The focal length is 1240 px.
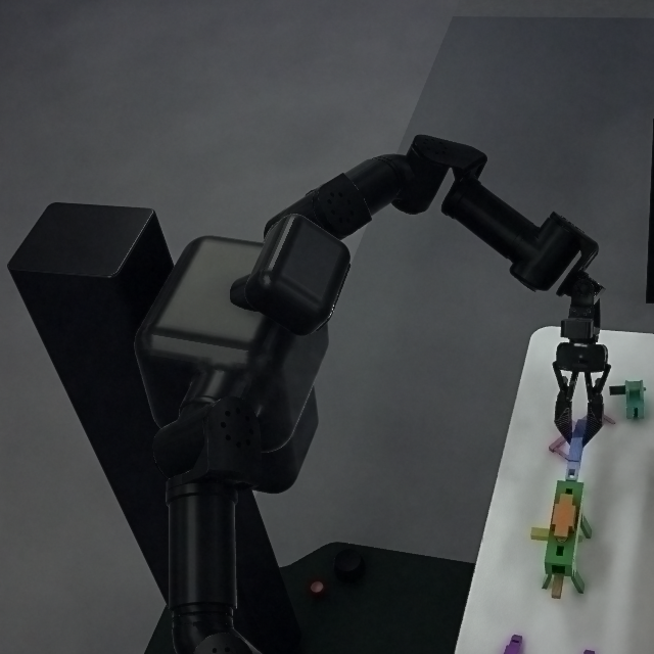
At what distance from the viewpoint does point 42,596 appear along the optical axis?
3.117m

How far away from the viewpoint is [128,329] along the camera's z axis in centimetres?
175.6

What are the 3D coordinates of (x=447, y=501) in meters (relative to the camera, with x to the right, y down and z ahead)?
(0.303, 0.440, 3.122)

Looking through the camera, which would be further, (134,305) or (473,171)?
(473,171)

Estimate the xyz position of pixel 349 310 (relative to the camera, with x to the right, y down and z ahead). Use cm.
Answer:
(6.9, -5.0, 368.9)

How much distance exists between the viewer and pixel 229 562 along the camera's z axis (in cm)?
154.9

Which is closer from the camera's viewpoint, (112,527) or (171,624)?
(171,624)

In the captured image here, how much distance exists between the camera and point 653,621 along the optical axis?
1905 mm

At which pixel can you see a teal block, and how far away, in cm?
(636, 396), 218.9 cm

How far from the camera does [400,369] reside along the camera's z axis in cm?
348.0

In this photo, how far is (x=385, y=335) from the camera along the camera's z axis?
3.586m

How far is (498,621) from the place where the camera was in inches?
76.91

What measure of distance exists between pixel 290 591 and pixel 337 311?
1.237m

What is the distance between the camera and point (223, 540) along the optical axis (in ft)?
5.093

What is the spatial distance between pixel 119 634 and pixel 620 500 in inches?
56.34

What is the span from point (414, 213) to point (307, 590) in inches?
35.86

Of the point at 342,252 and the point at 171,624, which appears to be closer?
the point at 342,252

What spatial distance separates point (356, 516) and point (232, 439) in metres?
1.611
